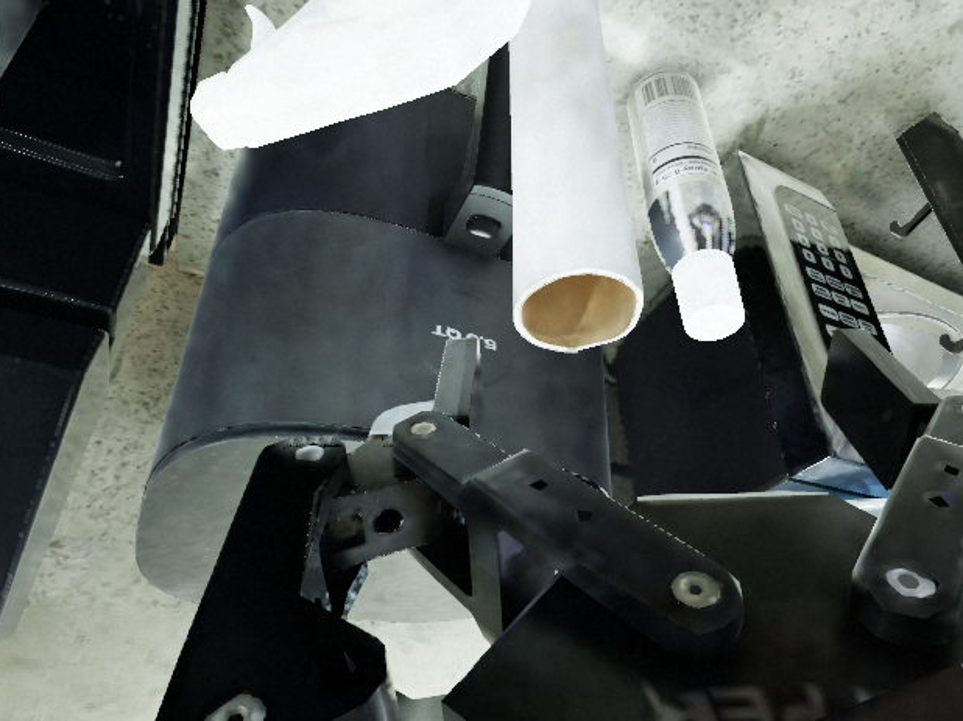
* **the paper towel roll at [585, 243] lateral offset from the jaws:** 10 mm left
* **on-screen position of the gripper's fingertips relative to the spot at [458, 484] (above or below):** above
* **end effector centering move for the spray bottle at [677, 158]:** 65 mm right, then 4 mm up
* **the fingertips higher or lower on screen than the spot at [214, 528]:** higher
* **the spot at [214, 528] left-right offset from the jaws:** 200 mm left
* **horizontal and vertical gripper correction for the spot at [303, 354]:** 136 mm left, then 59 mm down
